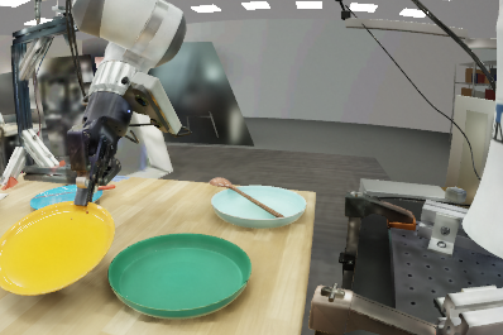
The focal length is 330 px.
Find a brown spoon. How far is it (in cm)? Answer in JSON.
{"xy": [226, 182], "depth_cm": 70.4}
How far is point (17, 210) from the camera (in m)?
0.64
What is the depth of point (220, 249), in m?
0.47
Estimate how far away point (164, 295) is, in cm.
37.6
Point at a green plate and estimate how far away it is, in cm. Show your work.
Position in the image: (195, 269)
Edges: (107, 276), (249, 276)
Apparent span = 249 - 107 = 142 px
Physical span ~ 18.3 cm
Depth = focal length * physical span / apparent span = 330 * 18.3 / 142 = 42.5 cm
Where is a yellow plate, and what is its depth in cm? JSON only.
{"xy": [36, 254], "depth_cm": 36.4}
